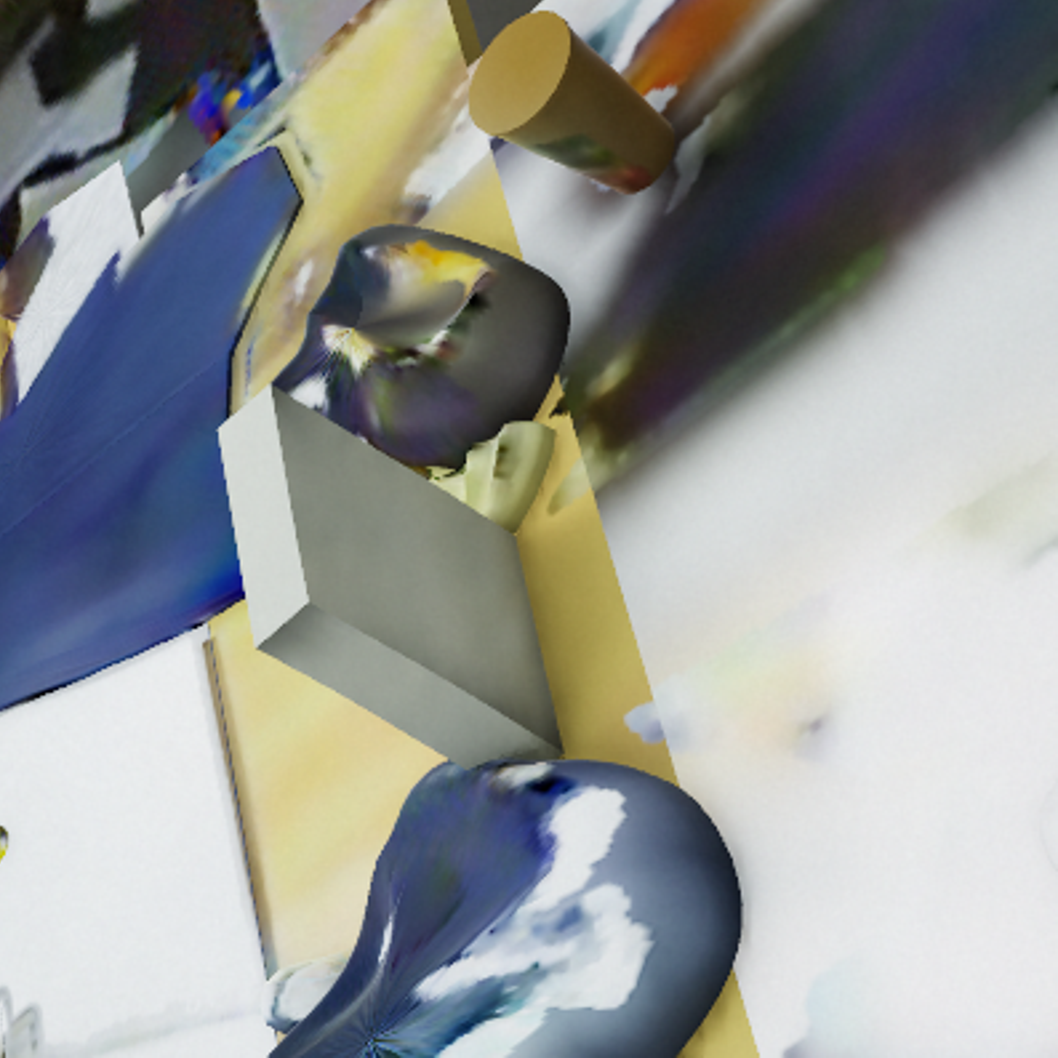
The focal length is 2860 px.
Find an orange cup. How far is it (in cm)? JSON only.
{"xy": [619, 150], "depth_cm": 196.1}
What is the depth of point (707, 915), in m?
1.654
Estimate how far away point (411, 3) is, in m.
2.313
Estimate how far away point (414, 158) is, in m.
2.221
